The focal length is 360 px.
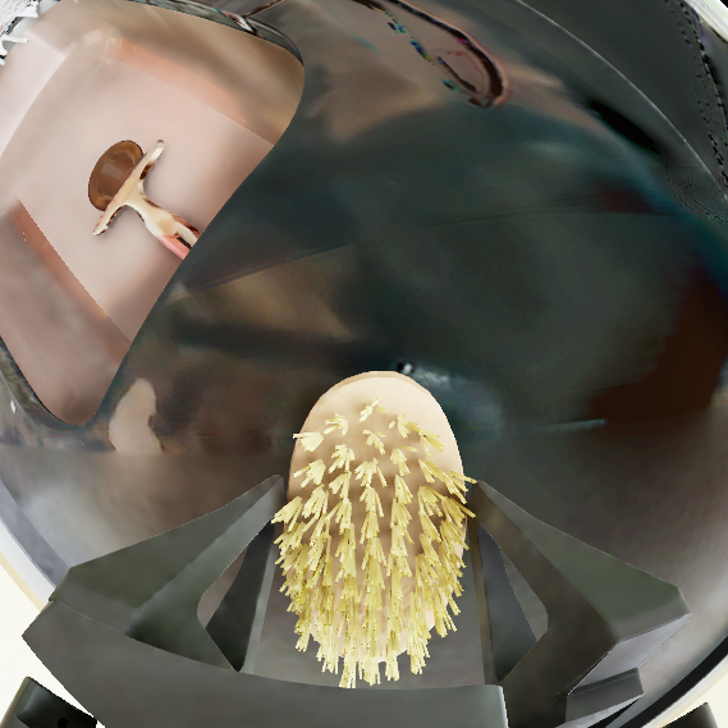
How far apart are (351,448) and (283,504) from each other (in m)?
0.031

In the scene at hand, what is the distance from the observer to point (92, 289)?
291 millimetres

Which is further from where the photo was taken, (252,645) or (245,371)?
(245,371)

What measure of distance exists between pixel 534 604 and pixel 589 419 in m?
0.117

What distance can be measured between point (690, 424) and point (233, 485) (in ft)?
0.844

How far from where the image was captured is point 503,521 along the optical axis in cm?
7.8

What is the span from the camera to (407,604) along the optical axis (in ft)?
0.369

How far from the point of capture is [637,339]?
0.142 metres

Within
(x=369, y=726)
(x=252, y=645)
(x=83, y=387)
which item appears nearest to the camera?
(x=369, y=726)

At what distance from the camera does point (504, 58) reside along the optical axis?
0.424 ft

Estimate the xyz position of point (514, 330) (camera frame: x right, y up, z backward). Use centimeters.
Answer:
(6.6, 1.5, -14.6)

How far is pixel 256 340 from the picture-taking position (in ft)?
0.502

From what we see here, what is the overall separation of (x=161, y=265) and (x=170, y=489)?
218 mm

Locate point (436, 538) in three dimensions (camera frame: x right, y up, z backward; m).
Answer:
(0.021, -0.050, -0.093)

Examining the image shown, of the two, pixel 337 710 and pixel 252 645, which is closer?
pixel 337 710

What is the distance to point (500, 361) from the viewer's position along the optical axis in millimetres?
148

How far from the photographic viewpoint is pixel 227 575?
0.170 m
